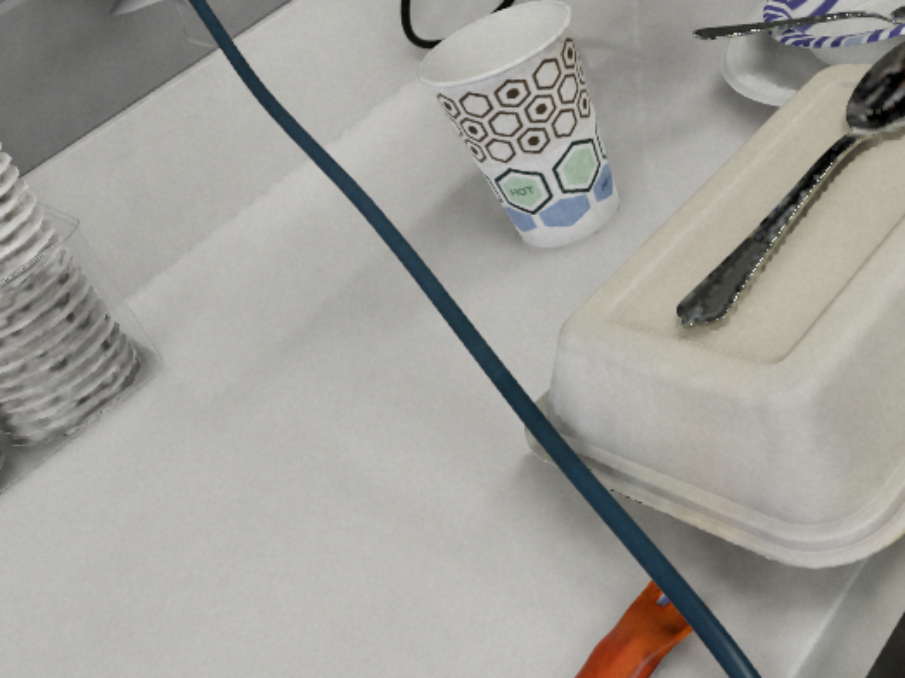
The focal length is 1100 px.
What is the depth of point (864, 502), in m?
0.335
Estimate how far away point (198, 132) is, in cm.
81.5
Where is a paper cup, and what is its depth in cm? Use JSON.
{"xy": [552, 191], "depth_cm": 58.6}
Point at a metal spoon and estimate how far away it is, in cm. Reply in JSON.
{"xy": [883, 101], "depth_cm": 44.5}
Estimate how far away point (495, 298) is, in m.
0.590
